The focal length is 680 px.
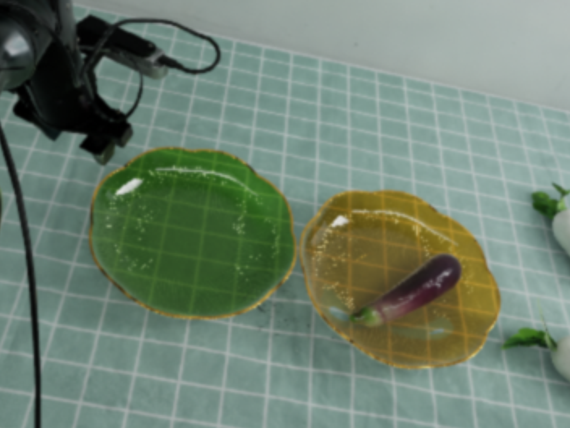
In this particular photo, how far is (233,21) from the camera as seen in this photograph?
1077 millimetres

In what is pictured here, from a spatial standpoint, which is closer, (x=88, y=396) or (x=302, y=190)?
(x=88, y=396)

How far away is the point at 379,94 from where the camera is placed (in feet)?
3.56

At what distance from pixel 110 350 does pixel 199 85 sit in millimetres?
440

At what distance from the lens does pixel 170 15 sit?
1.07 m

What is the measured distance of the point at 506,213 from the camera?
99.2cm

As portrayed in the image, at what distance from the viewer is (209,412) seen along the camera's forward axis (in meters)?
0.72

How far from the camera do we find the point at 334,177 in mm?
955

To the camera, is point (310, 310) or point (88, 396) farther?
point (310, 310)

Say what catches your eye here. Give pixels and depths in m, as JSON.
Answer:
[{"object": "green plate", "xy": [164, 255], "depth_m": 0.813}]

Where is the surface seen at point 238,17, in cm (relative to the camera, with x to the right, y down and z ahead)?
(-7.4, -31.3, 106.9)

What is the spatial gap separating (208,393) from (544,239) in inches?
20.88

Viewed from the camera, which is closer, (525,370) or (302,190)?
(525,370)

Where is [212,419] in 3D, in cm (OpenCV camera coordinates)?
(-7.5, 21.0, 71.3)

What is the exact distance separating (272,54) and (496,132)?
37.4 cm

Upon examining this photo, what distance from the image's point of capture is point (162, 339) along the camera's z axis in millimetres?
748

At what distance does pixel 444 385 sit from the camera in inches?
31.65

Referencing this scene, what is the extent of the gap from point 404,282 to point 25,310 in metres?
0.43
